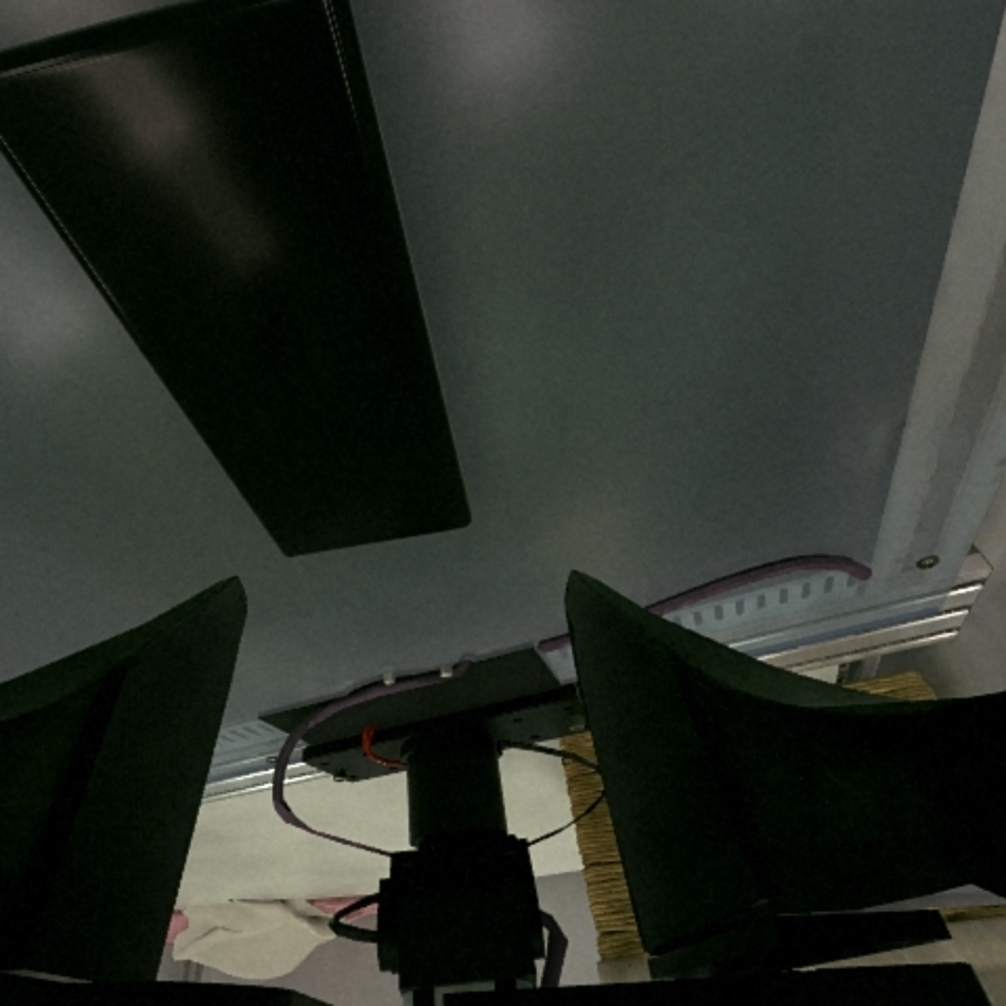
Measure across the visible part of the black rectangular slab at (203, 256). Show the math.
Actual span ~ 14.2 cm
Endpoints: (145, 10), (270, 538)
Span in the image = sqrt((270 - 145)**2 + (538 - 10)**2) = 543 px
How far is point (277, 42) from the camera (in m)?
0.10
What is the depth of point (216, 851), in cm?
66.8
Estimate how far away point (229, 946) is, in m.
1.03
